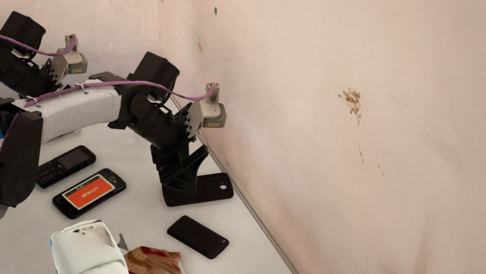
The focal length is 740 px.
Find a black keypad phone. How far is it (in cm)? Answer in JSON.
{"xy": [80, 155], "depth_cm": 146.8}
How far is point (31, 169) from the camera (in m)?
1.01
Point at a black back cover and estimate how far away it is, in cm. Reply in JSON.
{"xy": [188, 227], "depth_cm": 134.0}
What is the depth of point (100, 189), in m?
1.40
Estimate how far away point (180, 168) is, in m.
1.27
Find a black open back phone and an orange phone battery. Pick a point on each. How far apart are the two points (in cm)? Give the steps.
Black open back phone: at (111, 176), depth ~ 143.1 cm
Orange phone battery: at (78, 197), depth ~ 138.4 cm
Difference in the image plane ~ 6.6 cm
Depth difference = 143.1 - 138.4 = 4.7 cm
Distance = sqrt(difference in the image plane**2 + depth difference**2) = sqrt(6.6**2 + 4.7**2) = 8.1 cm
